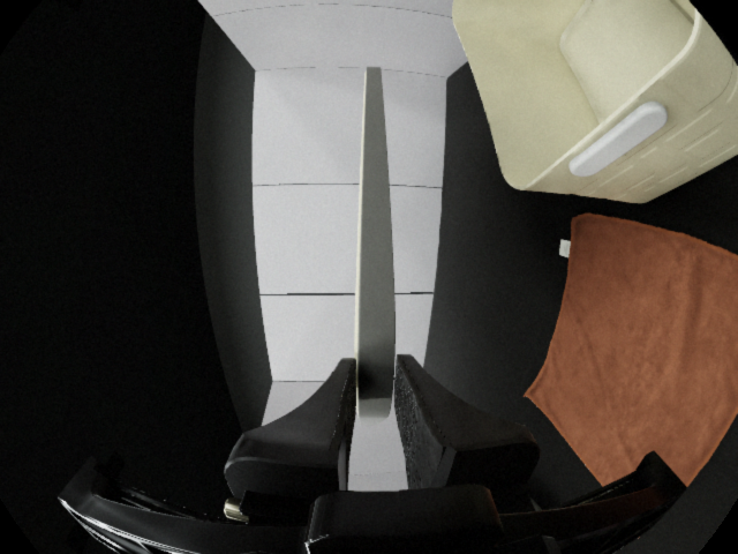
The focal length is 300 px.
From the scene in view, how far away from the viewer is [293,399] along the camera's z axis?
1082 mm

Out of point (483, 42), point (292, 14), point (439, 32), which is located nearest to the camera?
point (483, 42)

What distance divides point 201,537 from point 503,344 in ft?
2.18

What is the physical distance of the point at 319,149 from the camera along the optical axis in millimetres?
901

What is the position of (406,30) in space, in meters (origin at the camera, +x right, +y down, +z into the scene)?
(0.091, -0.598, 0.542)

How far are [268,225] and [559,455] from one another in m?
1.02

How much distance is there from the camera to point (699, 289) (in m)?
0.17

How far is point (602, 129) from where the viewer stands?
126 mm

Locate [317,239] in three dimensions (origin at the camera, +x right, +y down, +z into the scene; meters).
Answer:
(-0.176, -0.129, 1.003)

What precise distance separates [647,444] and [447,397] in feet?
1.24

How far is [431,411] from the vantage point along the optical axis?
6.9cm

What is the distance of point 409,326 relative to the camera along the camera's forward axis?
1.16 m

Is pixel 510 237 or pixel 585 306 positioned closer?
pixel 585 306

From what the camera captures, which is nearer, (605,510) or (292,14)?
(605,510)

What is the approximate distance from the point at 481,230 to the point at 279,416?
93.1 centimetres

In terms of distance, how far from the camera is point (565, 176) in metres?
0.19

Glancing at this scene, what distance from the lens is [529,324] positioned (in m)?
0.50
